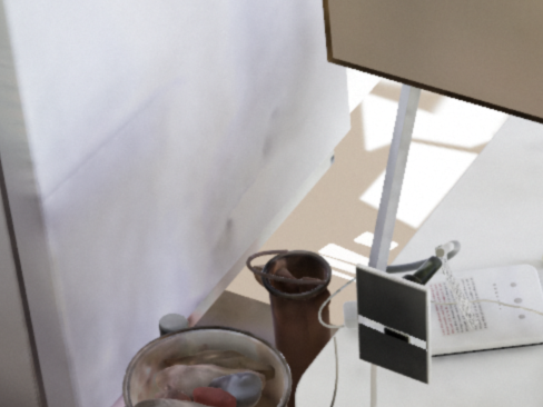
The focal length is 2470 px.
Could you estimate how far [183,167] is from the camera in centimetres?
335.5

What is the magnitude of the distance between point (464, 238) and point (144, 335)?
91.6 cm

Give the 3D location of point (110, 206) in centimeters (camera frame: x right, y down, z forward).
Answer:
(-21.0, 0.4, 321.3)

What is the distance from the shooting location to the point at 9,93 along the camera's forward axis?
296.4cm

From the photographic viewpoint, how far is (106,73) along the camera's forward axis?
10.194 feet

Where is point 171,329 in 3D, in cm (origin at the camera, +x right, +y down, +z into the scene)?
(-11.9, 15.1, 295.6)

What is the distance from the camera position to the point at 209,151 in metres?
3.410

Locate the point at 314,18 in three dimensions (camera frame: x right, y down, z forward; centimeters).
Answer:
(6.2, -26.8, 357.4)

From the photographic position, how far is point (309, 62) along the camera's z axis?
3603 millimetres

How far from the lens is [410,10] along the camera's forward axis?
1943 millimetres

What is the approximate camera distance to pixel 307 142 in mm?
3674

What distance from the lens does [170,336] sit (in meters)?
2.933

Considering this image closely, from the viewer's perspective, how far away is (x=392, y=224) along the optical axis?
2.378 meters

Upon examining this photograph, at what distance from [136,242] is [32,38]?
1.496ft
